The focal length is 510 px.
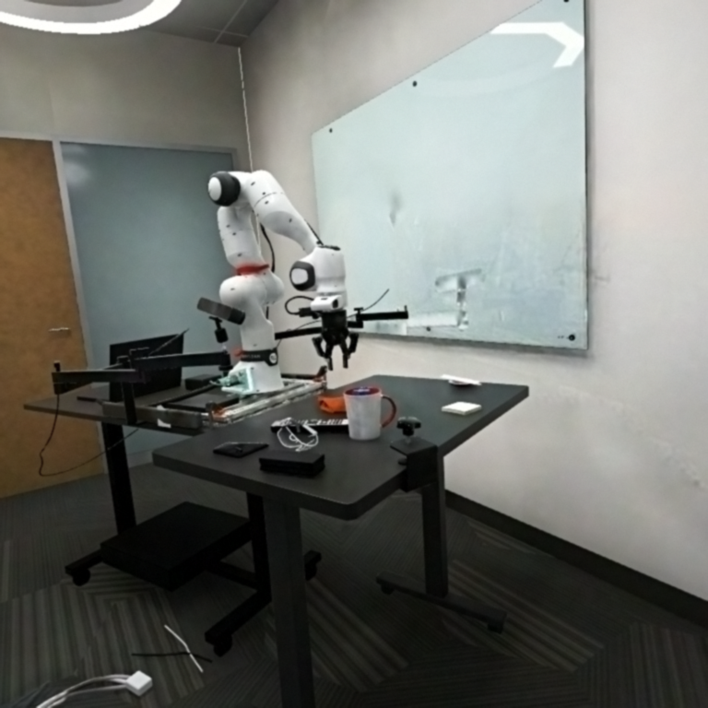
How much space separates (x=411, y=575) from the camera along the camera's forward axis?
81.49 inches

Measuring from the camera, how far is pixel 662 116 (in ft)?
5.036

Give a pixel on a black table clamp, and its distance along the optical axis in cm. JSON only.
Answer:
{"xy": [417, 462], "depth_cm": 99.2}

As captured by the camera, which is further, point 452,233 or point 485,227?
point 452,233

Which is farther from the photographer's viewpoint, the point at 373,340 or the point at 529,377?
the point at 373,340

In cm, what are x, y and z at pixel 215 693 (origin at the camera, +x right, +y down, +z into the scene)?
(-42.2, 103.4, 154.5)

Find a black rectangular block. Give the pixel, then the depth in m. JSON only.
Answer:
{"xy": [277, 458], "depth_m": 1.024}

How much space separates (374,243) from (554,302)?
115.8 cm

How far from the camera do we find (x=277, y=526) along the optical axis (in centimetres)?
114.0

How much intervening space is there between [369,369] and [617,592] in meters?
1.676

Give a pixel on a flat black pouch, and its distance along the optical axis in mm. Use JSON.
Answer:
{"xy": [239, 448], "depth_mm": 1136}

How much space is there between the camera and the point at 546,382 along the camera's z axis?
202.1 cm

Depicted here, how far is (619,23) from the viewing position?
159.8cm

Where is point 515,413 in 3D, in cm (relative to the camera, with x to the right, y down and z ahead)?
(69.3, 25.5, 217.2)

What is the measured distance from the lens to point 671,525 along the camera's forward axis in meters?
1.691

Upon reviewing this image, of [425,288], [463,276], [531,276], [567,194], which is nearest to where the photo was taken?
[567,194]

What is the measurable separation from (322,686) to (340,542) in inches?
33.37

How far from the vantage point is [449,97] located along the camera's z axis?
2180 mm

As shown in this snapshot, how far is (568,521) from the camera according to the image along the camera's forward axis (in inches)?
79.93

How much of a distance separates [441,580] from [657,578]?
74.6 centimetres
